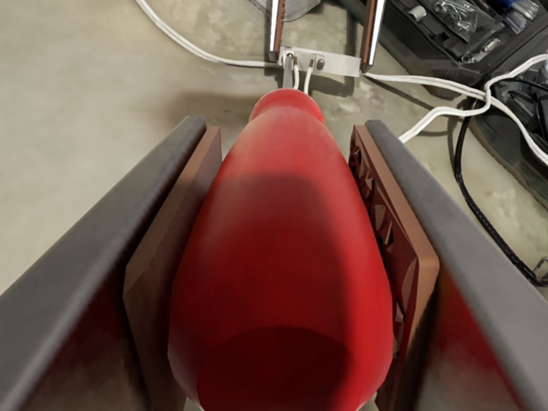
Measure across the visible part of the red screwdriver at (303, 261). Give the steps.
Actual size ≈ 2.3 cm
Endpoints: (195, 222), (392, 293)
Size in the image = sqrt((392 - 195)^2 + (293 - 222)^2) = 209 px
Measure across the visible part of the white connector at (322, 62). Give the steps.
Actual size ≈ 5.7 cm
Endpoints: (278, 55), (360, 69)
Size in the image = sqrt((360 - 278)^2 + (69 - 55)^2) = 83 px
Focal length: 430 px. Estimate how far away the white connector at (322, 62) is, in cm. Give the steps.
Distance = focal length * actual size / size in the image = 430 * 5.7 / 83 = 29.5 cm
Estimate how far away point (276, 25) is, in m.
0.280
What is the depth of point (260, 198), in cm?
4.6
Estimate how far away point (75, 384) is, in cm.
3.2
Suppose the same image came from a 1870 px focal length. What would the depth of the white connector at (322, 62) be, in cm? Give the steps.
Distance = focal length * actual size / size in the image = 1870 * 5.7 / 83 = 128.4 cm
